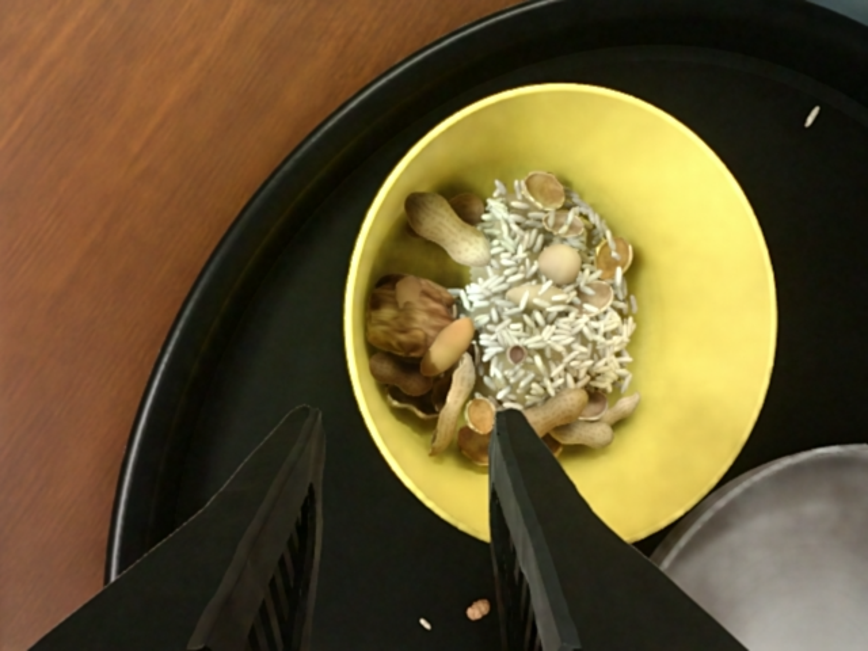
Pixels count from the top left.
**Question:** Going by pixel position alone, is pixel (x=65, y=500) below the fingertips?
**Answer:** Yes.

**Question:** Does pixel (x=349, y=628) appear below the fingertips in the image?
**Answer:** Yes.

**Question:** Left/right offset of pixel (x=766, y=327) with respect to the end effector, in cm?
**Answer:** Right by 9.6 centimetres.

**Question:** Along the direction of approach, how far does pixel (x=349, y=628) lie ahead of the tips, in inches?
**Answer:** 1.3 inches.

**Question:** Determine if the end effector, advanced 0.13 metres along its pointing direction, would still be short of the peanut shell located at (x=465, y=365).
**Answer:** No.

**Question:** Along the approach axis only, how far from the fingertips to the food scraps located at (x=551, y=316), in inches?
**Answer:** 3.4 inches.

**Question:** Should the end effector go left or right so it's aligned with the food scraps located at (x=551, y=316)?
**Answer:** Right.

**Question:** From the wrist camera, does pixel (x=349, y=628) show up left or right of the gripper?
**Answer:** Left.

